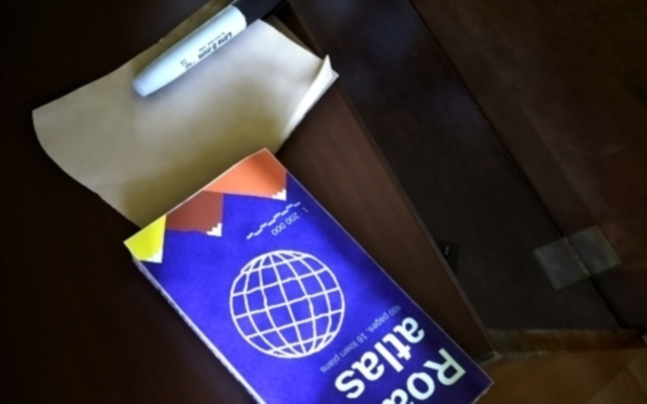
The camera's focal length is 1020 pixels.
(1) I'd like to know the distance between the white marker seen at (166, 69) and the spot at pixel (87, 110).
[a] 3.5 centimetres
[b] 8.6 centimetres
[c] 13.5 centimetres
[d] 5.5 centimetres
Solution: d
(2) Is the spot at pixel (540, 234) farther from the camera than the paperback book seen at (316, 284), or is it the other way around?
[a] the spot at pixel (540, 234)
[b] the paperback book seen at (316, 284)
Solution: a
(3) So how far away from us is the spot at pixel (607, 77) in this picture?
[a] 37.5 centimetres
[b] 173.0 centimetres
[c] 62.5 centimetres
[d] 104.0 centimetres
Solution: d
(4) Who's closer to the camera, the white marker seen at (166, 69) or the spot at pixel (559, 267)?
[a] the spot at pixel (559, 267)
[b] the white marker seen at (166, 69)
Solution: b
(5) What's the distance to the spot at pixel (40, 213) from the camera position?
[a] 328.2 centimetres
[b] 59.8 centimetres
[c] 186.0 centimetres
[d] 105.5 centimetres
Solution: b
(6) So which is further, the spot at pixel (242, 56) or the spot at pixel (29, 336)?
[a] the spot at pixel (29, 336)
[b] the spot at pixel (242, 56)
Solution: b
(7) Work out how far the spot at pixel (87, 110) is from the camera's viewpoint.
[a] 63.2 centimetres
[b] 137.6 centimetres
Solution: a
